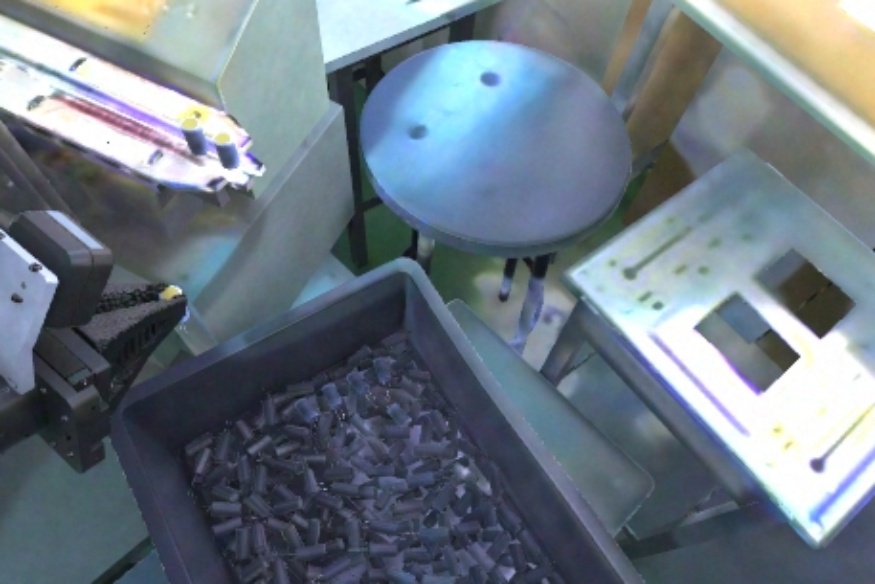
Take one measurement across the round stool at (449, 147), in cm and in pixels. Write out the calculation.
Actual span ≈ 32.4 cm
Edges: (369, 96), (587, 236)
Span in pixels = √((587 - 369)² + (236 - 96)²) = 259 px
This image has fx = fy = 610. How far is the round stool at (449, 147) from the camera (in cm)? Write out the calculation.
Depth = focal length × actual span / span in pixels = 610 × 32.4 / 259 = 76.3 cm
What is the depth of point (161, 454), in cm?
58.0
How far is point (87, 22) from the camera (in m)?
0.463
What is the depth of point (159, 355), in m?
0.622
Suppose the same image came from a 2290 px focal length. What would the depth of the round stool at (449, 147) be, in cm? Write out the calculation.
Depth = focal length × actual span / span in pixels = 2290 × 32.4 / 259 = 286.5 cm
